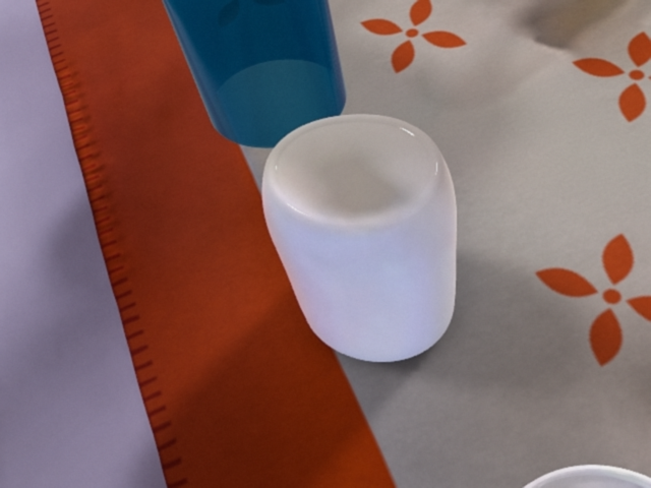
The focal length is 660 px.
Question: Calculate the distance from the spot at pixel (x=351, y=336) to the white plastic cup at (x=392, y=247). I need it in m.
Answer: 0.062

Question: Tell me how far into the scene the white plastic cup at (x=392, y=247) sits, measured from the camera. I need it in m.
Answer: 0.191

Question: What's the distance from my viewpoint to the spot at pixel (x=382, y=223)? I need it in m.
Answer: 0.186

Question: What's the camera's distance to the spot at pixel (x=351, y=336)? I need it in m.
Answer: 0.243

